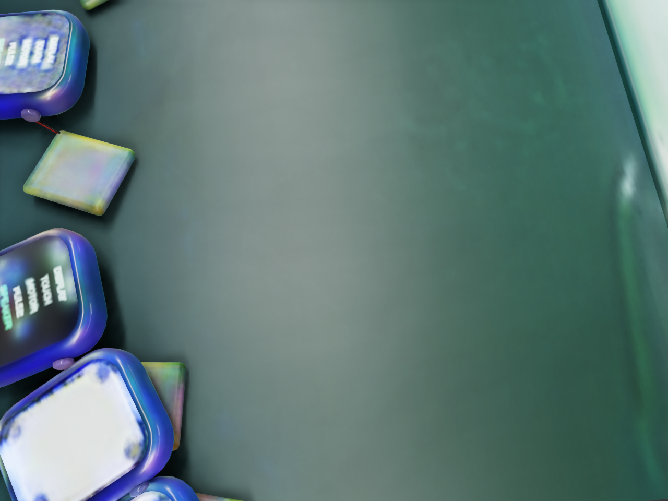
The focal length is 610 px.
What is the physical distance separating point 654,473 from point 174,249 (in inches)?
6.52

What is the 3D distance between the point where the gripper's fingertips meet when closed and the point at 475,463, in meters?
0.107

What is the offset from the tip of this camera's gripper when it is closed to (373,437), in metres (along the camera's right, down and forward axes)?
(0.009, 0.013, 0.101)

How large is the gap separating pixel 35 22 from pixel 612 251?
0.214 m

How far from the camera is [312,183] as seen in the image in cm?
21.1

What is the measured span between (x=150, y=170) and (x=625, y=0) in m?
0.180

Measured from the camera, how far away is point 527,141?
0.693 ft

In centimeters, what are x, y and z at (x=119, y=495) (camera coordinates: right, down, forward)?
(-6.0, 6.9, 17.2)

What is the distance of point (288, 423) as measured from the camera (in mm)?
191

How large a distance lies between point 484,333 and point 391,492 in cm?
5.7

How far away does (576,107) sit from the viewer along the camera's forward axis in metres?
0.214

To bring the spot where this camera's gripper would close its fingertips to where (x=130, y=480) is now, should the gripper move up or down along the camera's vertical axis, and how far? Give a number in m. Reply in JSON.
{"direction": "down", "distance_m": 0.019}

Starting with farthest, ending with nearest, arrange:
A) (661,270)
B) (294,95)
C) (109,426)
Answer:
(294,95) → (661,270) → (109,426)

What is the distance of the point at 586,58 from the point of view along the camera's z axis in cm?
21.8

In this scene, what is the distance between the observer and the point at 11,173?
0.711ft

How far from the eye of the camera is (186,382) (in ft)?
0.642

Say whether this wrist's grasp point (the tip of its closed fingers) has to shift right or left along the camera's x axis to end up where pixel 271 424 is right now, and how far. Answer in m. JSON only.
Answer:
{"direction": "left", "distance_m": 0.023}

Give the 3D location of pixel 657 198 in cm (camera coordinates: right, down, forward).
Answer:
(10.8, -1.8, 20.4)

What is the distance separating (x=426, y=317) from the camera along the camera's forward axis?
0.197 metres

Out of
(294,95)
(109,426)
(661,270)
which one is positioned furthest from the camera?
(294,95)

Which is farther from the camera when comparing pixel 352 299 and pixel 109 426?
pixel 352 299

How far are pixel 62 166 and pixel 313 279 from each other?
9.5cm

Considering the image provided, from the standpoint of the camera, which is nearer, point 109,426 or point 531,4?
point 109,426

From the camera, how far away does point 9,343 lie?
183 mm

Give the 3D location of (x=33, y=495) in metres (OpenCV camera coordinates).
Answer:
(-0.086, 0.070, 0.175)

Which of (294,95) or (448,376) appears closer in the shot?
(448,376)

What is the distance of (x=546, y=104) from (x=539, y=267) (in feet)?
0.193
